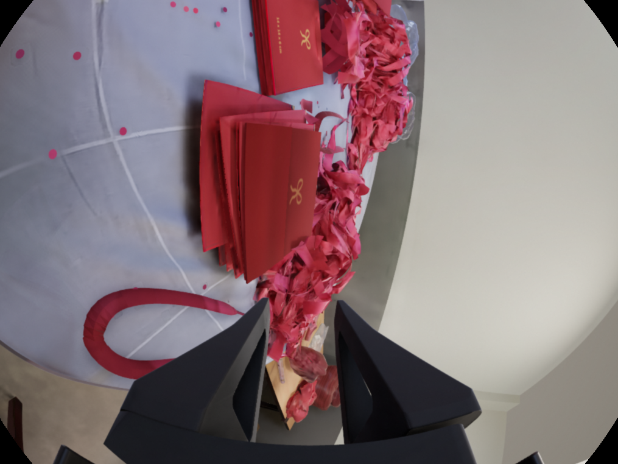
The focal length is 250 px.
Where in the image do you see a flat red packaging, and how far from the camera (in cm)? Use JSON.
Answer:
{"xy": [271, 196], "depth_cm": 22.3}

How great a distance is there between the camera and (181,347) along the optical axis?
0.209m

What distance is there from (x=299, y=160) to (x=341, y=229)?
0.191 metres

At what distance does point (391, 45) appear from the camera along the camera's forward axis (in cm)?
46.4

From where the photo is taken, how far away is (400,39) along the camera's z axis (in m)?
0.466

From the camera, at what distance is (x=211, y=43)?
0.160 metres

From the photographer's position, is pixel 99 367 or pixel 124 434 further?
pixel 99 367

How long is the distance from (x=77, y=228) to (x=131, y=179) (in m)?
0.051

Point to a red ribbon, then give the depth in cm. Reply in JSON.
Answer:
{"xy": [98, 316], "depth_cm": 12.0}

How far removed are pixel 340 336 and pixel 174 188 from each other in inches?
6.40

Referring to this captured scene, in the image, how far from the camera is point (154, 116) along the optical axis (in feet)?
0.461

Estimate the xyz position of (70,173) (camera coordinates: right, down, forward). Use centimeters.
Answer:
(-14.0, -3.4, 9.4)

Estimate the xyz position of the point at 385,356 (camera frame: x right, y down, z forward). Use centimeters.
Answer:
(2.0, 3.3, 5.8)

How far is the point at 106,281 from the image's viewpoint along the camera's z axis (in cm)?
13.0

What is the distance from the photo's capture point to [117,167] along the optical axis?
0.125 meters

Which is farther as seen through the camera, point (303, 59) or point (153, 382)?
point (303, 59)

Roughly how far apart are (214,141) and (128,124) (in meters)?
0.070

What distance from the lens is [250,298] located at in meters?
0.319

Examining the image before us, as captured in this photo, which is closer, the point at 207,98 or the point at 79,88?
the point at 79,88
